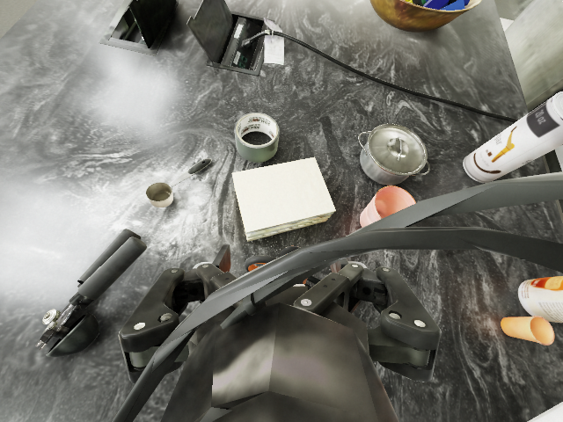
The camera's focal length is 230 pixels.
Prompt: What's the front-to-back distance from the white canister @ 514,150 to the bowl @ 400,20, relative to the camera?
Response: Approximately 0.216m.

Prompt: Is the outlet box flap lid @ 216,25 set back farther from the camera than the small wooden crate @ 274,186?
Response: Yes.

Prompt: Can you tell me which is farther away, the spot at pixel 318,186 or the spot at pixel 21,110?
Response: The spot at pixel 21,110 is further away.

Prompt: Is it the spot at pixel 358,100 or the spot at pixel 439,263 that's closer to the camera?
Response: That would be the spot at pixel 439,263.

